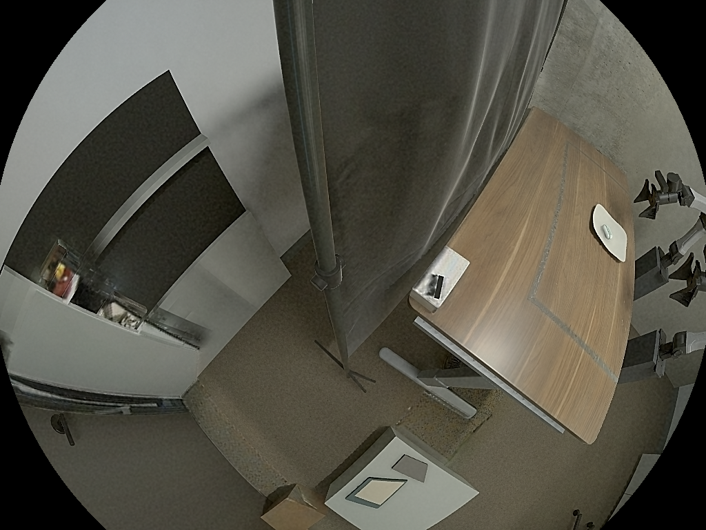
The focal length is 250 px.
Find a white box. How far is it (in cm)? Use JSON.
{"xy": [394, 466], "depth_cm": 83.5}
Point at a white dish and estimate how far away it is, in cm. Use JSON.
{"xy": [619, 244], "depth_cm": 56.8}
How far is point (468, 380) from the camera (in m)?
0.61
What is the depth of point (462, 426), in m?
1.10
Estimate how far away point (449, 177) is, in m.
0.39
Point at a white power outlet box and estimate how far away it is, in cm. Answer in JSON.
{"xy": [443, 268], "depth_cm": 52.7}
